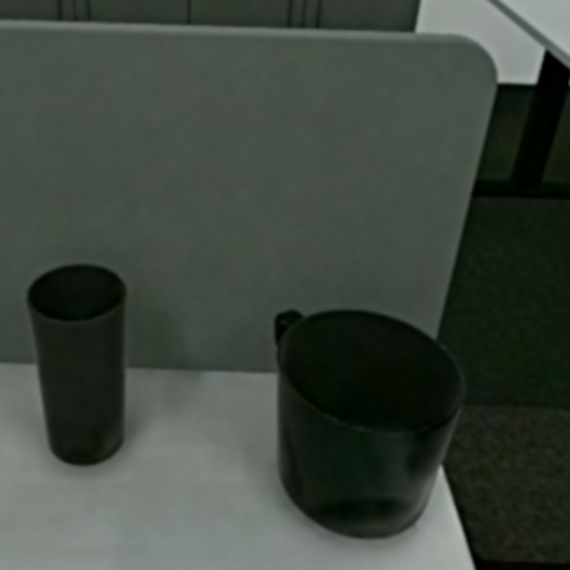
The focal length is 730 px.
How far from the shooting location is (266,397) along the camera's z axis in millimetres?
670

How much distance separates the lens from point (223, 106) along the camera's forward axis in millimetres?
532

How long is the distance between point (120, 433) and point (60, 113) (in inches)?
10.12

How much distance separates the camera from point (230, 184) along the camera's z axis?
0.57 m

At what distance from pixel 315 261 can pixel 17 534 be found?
0.31m

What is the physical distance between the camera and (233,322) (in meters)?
0.66

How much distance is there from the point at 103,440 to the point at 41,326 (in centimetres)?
12.1

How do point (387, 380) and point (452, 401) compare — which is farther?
point (387, 380)

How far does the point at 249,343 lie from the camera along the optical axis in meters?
0.67

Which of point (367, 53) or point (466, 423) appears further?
point (466, 423)

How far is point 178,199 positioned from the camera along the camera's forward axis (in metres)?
0.58

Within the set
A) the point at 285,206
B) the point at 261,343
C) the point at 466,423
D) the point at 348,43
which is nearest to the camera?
the point at 348,43

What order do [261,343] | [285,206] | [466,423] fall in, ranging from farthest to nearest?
1. [466,423]
2. [261,343]
3. [285,206]

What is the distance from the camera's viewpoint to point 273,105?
0.54 meters

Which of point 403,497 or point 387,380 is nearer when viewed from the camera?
point 403,497

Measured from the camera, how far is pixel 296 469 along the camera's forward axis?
0.55 meters

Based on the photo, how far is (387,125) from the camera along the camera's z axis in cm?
55.3

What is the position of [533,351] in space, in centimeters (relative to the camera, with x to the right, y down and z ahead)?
(60.4, 15.6, 193.9)

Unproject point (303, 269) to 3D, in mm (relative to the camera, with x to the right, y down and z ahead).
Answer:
(15, -14, 626)

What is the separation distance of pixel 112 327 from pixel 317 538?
0.21 metres

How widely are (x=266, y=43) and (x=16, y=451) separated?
376 millimetres

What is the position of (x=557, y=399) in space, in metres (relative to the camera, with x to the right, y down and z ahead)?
(0.611, 0.252, 1.810)

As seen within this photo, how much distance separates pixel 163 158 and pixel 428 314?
271 mm
